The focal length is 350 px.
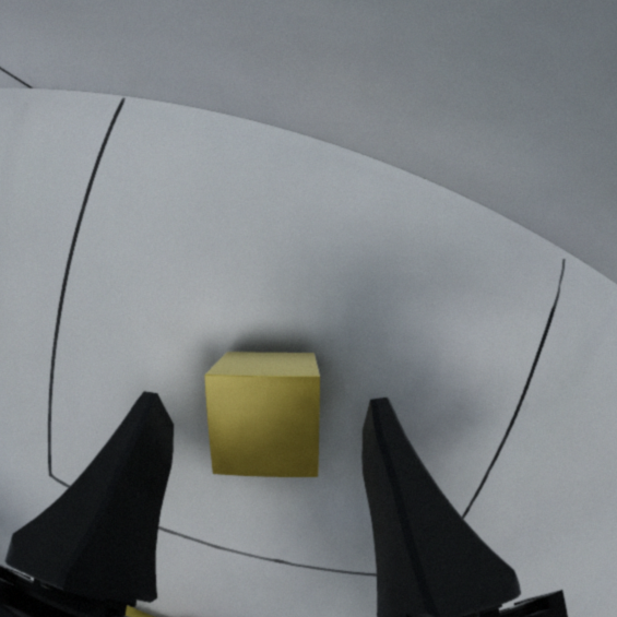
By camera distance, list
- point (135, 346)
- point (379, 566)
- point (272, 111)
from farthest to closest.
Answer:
point (135, 346), point (272, 111), point (379, 566)

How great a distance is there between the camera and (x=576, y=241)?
0.450 feet

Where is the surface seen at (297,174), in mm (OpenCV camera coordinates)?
(-5, -61, 149)

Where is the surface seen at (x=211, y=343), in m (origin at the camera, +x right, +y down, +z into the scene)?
(-0.044, 0.016, 0.153)

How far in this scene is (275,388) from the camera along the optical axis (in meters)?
0.12

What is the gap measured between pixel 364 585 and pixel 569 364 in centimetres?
18.4

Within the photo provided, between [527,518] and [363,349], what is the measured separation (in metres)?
0.17

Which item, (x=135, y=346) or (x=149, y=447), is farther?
(x=135, y=346)

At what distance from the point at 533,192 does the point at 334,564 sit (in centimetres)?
21.7

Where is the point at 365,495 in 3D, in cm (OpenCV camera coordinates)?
(3.0, 9.8, 16.2)

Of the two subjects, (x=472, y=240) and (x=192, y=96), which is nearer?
(x=192, y=96)

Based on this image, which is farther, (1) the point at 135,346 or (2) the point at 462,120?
(1) the point at 135,346

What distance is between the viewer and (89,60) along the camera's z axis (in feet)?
0.34

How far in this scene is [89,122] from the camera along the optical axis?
0.465 ft

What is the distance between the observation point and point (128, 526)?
0.07 metres

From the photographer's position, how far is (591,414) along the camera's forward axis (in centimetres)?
16.5

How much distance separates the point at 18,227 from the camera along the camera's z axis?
14.4cm

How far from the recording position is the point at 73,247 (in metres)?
0.15

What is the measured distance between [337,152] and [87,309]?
144 mm

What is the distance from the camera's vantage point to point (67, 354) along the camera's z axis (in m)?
0.15

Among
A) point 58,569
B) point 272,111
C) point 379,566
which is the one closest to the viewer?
point 58,569

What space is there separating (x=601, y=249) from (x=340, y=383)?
0.15m

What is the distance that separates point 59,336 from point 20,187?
9.2cm
